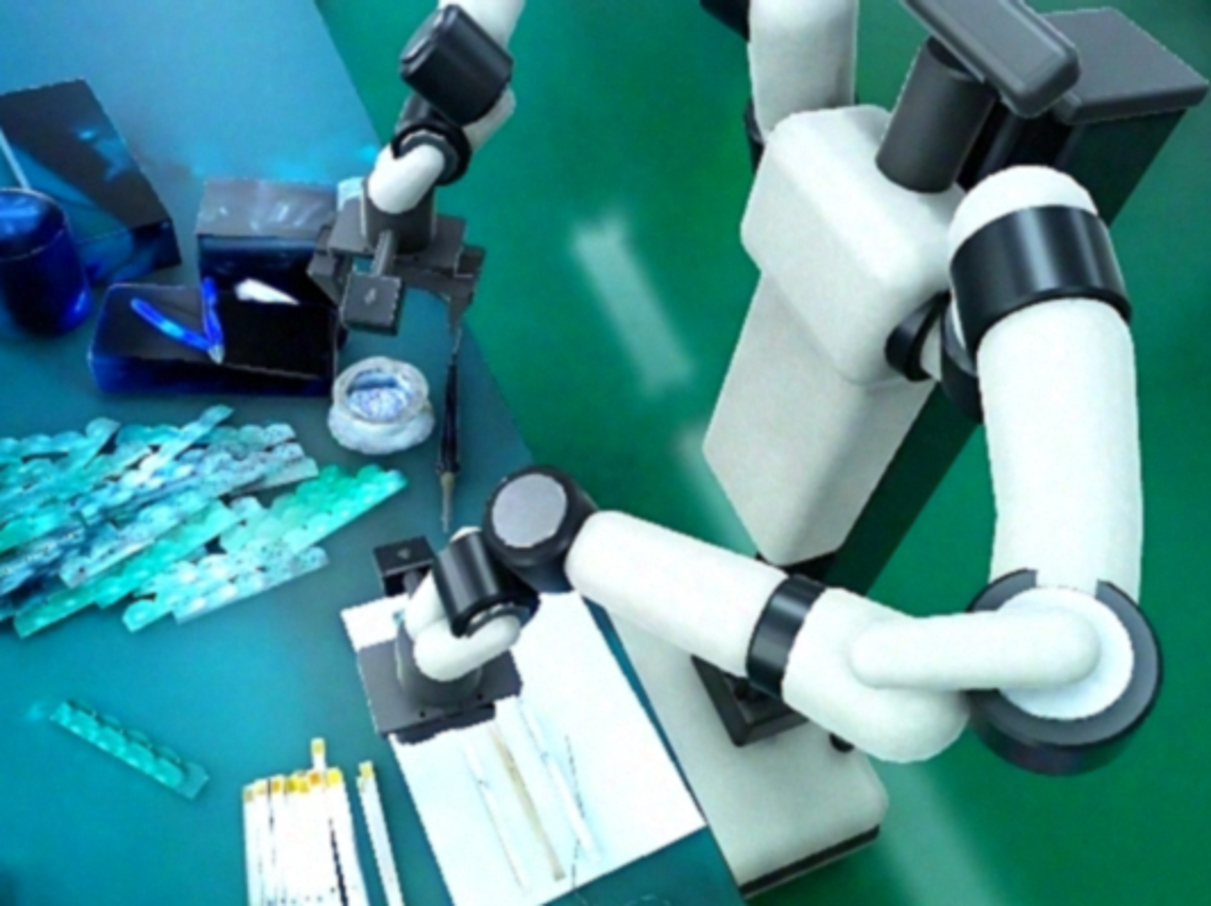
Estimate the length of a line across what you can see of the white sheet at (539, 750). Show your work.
Real size ≈ 20.2 cm
Opposite edges: (418, 812), (639, 701)
Size in the image = √((639 - 418)² + (812 - 701)²) = 247 px
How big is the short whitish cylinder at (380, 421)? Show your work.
Real size ≈ 10.3 cm
Opposite edges: (380, 357), (380, 456)
Size in the image = 456 - 357 = 99 px
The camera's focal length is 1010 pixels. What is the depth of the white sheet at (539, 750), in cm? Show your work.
Depth = focal length · real size / size in the image = 1010 · 20.2 / 247 = 82.6 cm
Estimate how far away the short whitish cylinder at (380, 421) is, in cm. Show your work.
Depth = focal length · real size / size in the image = 1010 · 10.3 / 99 = 105.1 cm
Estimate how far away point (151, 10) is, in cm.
141.4
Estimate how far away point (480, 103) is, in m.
0.69
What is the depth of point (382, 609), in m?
0.88
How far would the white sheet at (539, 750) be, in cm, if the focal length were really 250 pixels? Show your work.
Depth = focal length · real size / size in the image = 250 · 20.2 / 247 = 20.4 cm
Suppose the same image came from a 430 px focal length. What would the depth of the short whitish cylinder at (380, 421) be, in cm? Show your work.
Depth = focal length · real size / size in the image = 430 · 10.3 / 99 = 44.7 cm
